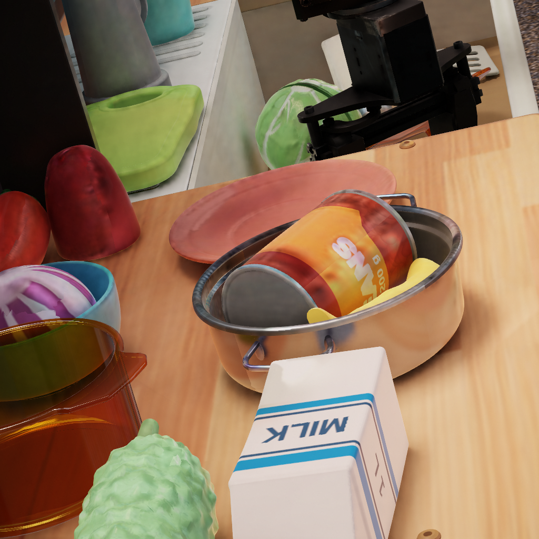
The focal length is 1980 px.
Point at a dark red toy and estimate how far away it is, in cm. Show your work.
Position in the image: (91, 182)
Edge pixels: (68, 147), (104, 257)
Size in the image = sqrt((104 - 68)^2 + (257 - 147)^2) = 116 px
Real size: about 5.0 cm
Distance = focal length * real size / size in the image = 1980 * 5.0 / 116 = 85.3 cm
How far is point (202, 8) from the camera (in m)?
1.185
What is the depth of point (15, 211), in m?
0.842
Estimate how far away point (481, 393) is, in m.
0.653
